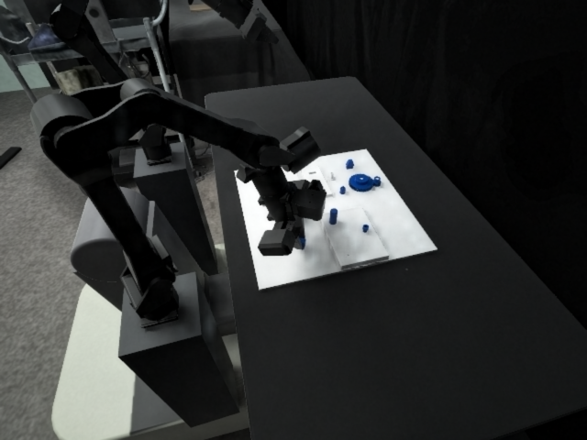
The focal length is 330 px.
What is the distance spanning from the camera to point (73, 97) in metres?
0.366

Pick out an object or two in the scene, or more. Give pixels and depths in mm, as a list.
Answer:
- large blue gear [369,183]: 833 mm

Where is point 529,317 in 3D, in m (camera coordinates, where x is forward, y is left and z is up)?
(0.595, -0.426, -0.176)

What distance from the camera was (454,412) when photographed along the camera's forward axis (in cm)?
49.3

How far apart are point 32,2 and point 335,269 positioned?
176.7cm

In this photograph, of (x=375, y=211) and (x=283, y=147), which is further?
(x=375, y=211)

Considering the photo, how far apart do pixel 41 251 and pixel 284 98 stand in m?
1.558

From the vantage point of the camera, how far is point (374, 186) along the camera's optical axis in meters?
0.839

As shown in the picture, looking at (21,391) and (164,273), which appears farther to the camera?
(21,391)

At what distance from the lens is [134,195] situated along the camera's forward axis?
32.78 inches

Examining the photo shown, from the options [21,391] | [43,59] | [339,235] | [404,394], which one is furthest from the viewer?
[43,59]

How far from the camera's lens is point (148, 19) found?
147.4 centimetres

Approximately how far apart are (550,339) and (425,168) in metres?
0.488

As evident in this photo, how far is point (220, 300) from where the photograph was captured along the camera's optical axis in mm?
1098

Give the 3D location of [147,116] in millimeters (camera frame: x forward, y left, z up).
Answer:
(373, 166, 117)

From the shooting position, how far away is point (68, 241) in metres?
1.810

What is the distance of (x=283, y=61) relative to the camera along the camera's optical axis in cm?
192.7

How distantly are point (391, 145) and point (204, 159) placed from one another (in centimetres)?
164.0
